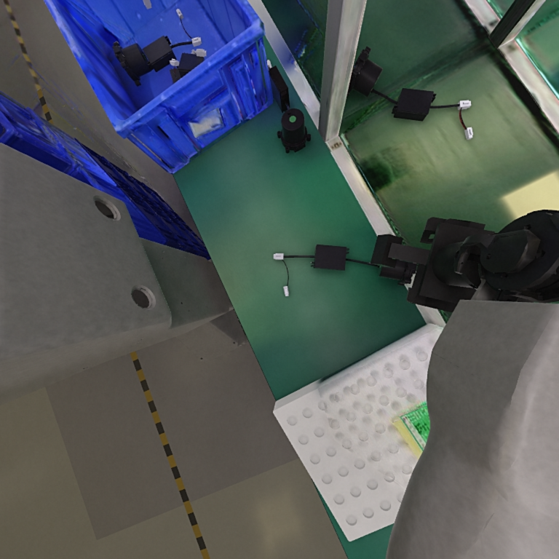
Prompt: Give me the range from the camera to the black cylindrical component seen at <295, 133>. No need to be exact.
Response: 0.48 m

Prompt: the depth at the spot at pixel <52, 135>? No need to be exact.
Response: 0.76 m

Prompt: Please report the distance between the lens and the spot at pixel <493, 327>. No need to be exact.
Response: 0.15 m

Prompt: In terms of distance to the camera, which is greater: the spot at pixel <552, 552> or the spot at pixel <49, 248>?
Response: the spot at pixel <49, 248>

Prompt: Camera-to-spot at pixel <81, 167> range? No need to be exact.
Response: 0.74 m

